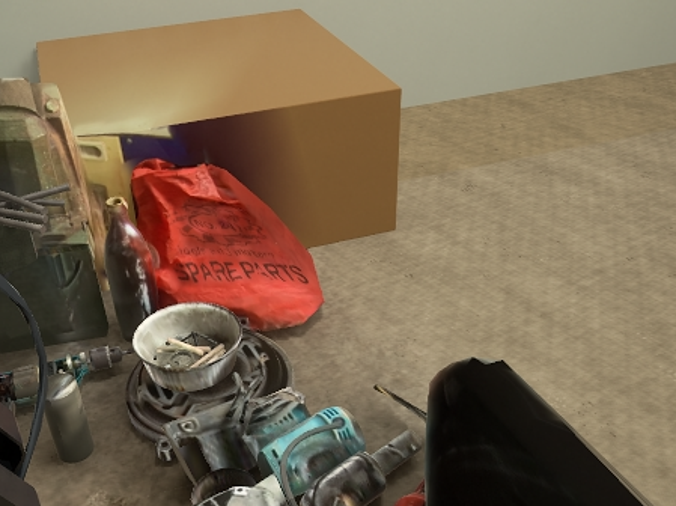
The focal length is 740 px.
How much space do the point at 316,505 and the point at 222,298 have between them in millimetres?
437

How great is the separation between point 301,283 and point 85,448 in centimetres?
44.9

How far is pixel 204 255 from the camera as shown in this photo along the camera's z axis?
4.064 ft

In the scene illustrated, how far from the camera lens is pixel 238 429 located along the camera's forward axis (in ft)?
3.122

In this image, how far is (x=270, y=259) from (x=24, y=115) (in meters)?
0.456

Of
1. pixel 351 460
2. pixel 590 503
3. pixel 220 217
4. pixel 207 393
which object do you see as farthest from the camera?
pixel 220 217

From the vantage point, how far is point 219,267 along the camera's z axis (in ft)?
4.051

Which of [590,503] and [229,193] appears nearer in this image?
[590,503]

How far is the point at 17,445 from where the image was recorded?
41.4cm

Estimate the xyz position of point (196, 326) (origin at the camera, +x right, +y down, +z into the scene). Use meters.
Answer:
(-0.228, 0.118, 1.170)

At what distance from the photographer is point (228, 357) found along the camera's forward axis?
106.5 cm

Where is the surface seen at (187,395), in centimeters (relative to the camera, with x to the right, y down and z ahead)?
(-22.0, 20.8, 105.9)

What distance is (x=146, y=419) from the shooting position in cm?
103.9

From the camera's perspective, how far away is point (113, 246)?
112.6 centimetres

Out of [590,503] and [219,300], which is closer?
[590,503]

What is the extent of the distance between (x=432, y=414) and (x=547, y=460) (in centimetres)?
12.0

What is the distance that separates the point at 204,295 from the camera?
3.977ft
